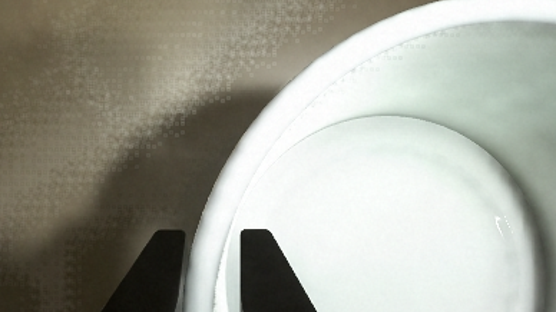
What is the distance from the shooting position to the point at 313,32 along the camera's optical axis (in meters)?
0.210

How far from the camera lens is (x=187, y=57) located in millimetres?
205

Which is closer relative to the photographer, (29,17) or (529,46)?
(529,46)

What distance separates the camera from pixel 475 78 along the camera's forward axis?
138 mm

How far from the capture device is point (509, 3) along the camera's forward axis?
0.106 m

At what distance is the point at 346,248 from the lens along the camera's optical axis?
0.169m

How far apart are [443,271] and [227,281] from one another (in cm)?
4.7

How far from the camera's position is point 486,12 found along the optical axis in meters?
0.106

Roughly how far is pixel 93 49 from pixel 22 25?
0.019m

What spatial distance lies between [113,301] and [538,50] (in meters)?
0.072

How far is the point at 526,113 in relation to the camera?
147 millimetres

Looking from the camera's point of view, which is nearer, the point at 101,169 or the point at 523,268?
the point at 523,268

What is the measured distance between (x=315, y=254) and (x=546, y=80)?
0.060 m

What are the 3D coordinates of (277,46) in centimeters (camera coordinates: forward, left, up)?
(20.8, 0.0, 2.9)

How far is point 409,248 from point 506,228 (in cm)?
2.1

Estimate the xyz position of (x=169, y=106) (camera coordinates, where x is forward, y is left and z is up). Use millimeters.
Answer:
(203, 28, 13)

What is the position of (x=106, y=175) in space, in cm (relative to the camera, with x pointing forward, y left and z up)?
(20.0, 4.3, -0.5)

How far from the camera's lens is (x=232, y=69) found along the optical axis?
0.677ft

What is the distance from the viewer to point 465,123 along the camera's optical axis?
0.164 m

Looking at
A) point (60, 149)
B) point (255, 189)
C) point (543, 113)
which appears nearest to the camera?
point (543, 113)

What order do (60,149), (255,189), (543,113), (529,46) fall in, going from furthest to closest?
(60,149), (255,189), (543,113), (529,46)

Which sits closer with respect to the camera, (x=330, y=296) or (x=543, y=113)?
(x=543, y=113)
